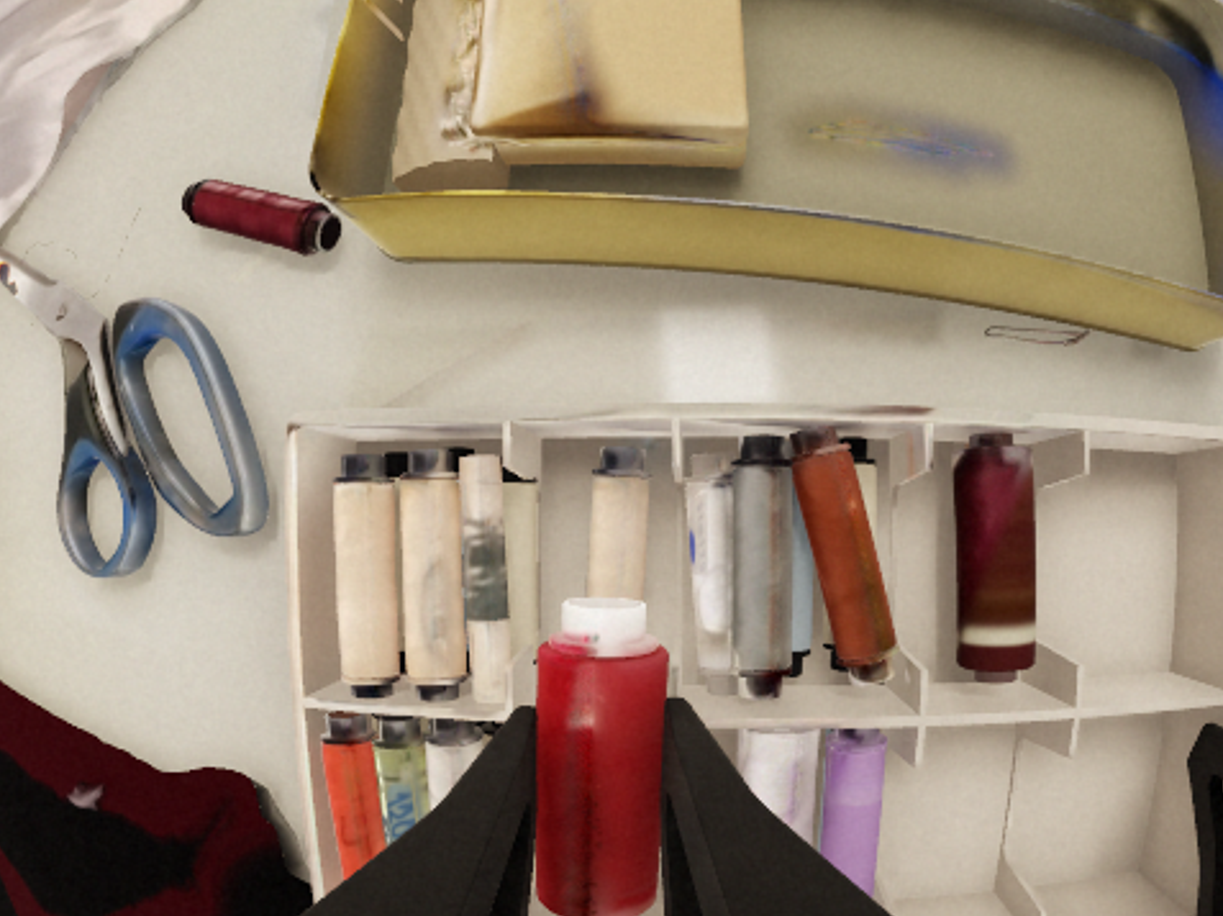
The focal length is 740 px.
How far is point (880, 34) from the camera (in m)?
0.179
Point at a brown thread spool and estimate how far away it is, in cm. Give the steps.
Pixel: (837, 478)
Edges: (812, 426), (876, 684)
Size in pixels = sqrt((876 - 812)^2 + (684 - 426)^2) = 266 px
Physical size ≈ 6.1 cm
Depth = focal length * physical size / size in pixels = 740 * 6.1 / 266 = 17.0 cm
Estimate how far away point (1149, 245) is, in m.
0.172
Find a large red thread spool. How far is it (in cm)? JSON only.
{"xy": [601, 801], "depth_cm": 10.8}
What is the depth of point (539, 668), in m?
0.113
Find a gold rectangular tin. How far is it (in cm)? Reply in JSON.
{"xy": [965, 78], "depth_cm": 17.7}
